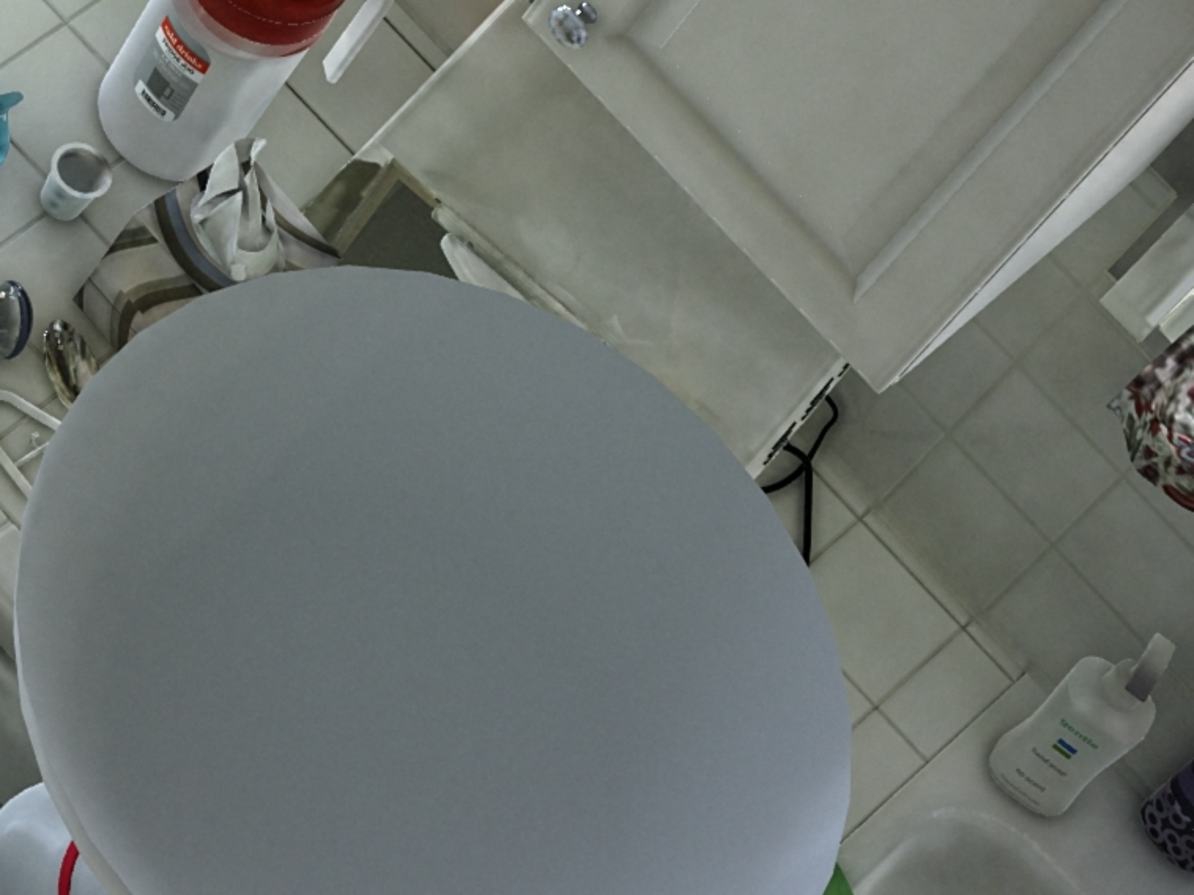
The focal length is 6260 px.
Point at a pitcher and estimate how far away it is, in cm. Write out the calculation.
Location: (155, 107)
Opposite edges: (138, 20), (265, 108)
Span in the image = √((265 - 138)² + (108 - 20)²) = 155 px
Actual span ≈ 11.3 cm
Depth = focal length · actual span / span in the image = 6260 · 11.3 / 155 = 456.4 cm
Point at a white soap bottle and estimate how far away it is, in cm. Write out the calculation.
Location: (1097, 709)
Opposite edges: (1045, 700), (1109, 765)
Span in the image = √((1109 - 1045)² + (765 - 700)²) = 91 px
Actual span ≈ 6.7 cm
Depth = focal length · actual span / span in the image = 6260 · 6.7 / 91 = 460.9 cm
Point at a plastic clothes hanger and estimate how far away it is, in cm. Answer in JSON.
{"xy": [55, 423], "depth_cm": 447.4}
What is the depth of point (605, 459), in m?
2.546
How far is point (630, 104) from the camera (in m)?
4.178
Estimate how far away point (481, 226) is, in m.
4.460
